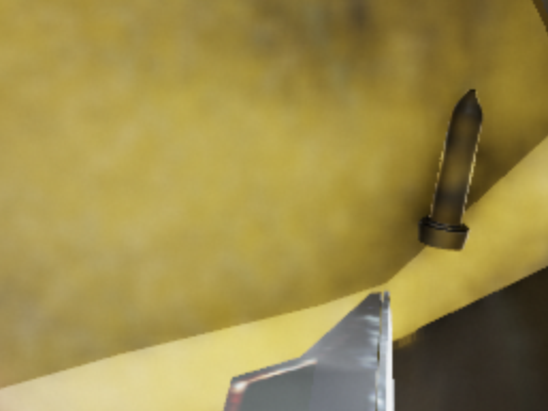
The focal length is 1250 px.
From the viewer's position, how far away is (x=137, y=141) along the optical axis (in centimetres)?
17.3

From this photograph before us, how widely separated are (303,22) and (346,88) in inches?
0.43

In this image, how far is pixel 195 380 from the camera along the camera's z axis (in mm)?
187

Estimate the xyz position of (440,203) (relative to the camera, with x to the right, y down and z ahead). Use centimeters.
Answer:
(2.3, 0.0, 17.2)

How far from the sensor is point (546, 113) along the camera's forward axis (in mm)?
174

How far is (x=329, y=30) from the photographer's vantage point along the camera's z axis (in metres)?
0.166

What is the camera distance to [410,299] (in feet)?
0.595

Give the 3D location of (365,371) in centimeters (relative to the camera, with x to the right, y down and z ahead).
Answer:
(0.7, 1.3, 9.6)

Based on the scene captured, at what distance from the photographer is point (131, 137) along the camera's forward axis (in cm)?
17.3

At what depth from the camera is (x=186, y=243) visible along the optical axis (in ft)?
0.588

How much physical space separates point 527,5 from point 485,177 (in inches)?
1.00

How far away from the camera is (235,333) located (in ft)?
0.607

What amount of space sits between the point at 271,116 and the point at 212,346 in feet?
0.122
